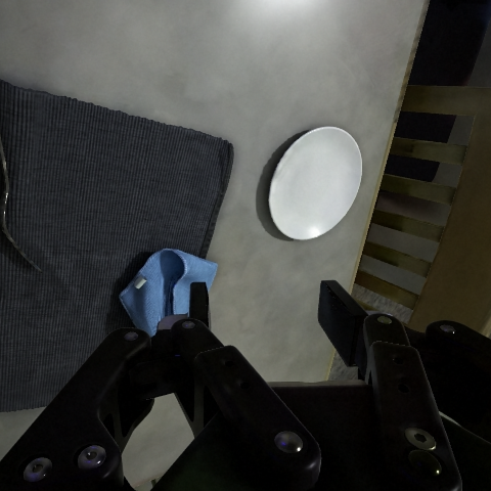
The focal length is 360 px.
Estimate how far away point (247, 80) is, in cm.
35.3
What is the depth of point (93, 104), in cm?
30.1
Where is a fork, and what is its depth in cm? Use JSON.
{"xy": [2, 201], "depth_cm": 28.9}
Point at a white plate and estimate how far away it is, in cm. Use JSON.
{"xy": [333, 165], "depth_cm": 44.3}
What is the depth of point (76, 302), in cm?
36.6
